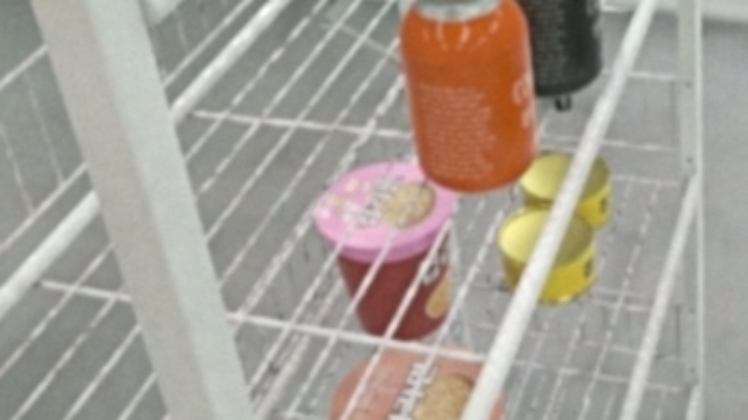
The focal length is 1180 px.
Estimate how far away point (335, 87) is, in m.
1.867
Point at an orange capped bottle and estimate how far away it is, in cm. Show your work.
Pixel: (442, 61)
Endpoints: (403, 69), (529, 57)
Size in the image = √((529 − 403)² + (69 − 57)²) = 127 px
True size ≈ 6.3 cm
Depth = focal length × true size ÷ size in the image = 1180 × 6.3 ÷ 127 = 58.5 cm
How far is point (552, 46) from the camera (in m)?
0.652
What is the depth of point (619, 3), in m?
1.893
